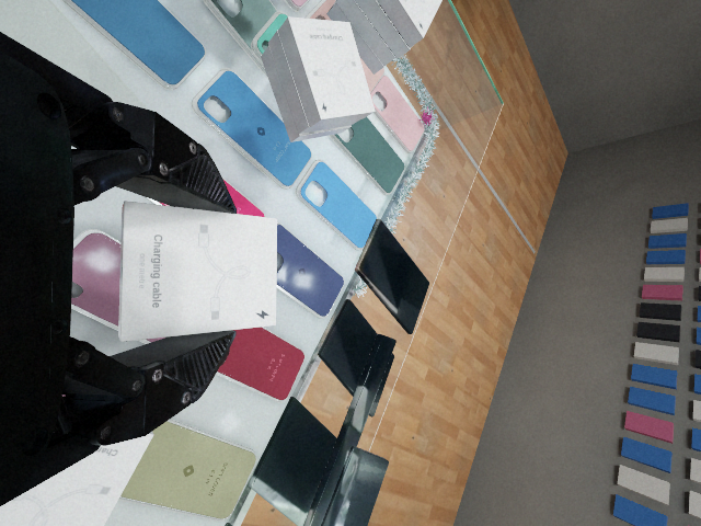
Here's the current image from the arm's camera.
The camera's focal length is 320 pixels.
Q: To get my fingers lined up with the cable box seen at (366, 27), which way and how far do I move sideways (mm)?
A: I'd say 88 millimeters to the right.
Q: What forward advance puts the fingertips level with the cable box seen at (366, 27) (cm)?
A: Something like 14.0 centimeters.
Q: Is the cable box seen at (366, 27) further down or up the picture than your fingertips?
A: In the picture, the cable box seen at (366, 27) appears further up.
